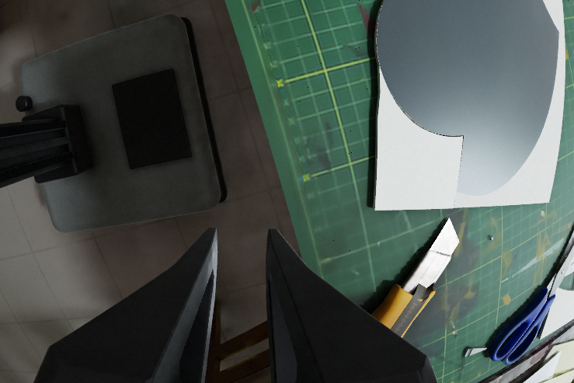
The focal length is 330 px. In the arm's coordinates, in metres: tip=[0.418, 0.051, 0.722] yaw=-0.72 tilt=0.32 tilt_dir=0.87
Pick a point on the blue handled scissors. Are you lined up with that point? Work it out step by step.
Blue handled scissors: pixel (532, 325)
Going straight down, the gripper lands at: (247, 124)
Gap right in the image ≈ 0.242 m
Gap up in the image ≈ -0.112 m
Image right, in the arm's axes = (cos(yaw), sin(yaw)) = (cos(-0.72), sin(-0.72)) = (0.752, -0.659)
Image up, in the arm's axes = (-sin(yaw), cos(yaw)) = (0.659, 0.752)
Move = gap right × image right + gap up × image up = 0.242 × (0.752, -0.659) + (-0.112) × (0.659, 0.752) = (0.108, -0.244) m
Target = tip + move = (0.418, 0.051) + (0.108, -0.244) = (0.526, -0.193) m
Distance to move = √(0.108² + (-0.244)²) = 0.267 m
Lined up (within 0.02 m)? 0.267 ≥ 0.02, so no
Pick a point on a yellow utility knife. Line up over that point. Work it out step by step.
Yellow utility knife: pixel (427, 268)
Going straight down, the gripper lands at: (247, 124)
Gap right in the image ≈ 0.109 m
Gap up in the image ≈ -0.041 m
Image right, in the arm's axes = (cos(yaw), sin(yaw)) = (cos(-0.72), sin(-0.72)) = (0.752, -0.659)
Image up, in the arm's axes = (-sin(yaw), cos(yaw)) = (0.659, 0.752)
Move = gap right × image right + gap up × image up = 0.109 × (0.752, -0.659) + (-0.041) × (0.659, 0.752) = (0.055, -0.103) m
Target = tip + move = (0.418, 0.051) + (0.055, -0.103) = (0.473, -0.052) m
Distance to move = √(0.055² + (-0.103)²) = 0.117 m
Already lined up (within 0.02 m)? 0.117 ≥ 0.02, so no
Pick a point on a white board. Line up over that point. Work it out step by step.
White board: pixel (498, 76)
Going straight down, the gripper lands at: (247, 124)
Gap right in the image ≈ 0.149 m
Gap up in the image ≈ 0.075 m
Image right, in the arm's axes = (cos(yaw), sin(yaw)) = (cos(-0.72), sin(-0.72)) = (0.752, -0.659)
Image up, in the arm's axes = (-sin(yaw), cos(yaw)) = (0.659, 0.752)
Move = gap right × image right + gap up × image up = 0.149 × (0.752, -0.659) + 0.075 × (0.659, 0.752) = (0.161, -0.042) m
Target = tip + move = (0.418, 0.051) + (0.161, -0.042) = (0.579, 0.009) m
Distance to move = √(0.161² + (-0.042)²) = 0.166 m
Already lined up (within 0.02 m)? 0.166 ≥ 0.02, so no
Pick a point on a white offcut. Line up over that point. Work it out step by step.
White offcut: pixel (561, 312)
Going straight down, the gripper lands at: (247, 124)
Gap right in the image ≈ 0.294 m
Gap up in the image ≈ -0.116 m
Image right, in the arm's axes = (cos(yaw), sin(yaw)) = (cos(-0.72), sin(-0.72)) = (0.752, -0.659)
Image up, in the arm's axes = (-sin(yaw), cos(yaw)) = (0.659, 0.752)
Move = gap right × image right + gap up × image up = 0.294 × (0.752, -0.659) + (-0.116) × (0.659, 0.752) = (0.145, -0.281) m
Target = tip + move = (0.418, 0.051) + (0.145, -0.281) = (0.563, -0.230) m
Distance to move = √(0.145² + (-0.281)²) = 0.316 m
Already lined up (within 0.02 m)? 0.316 ≥ 0.02, so no
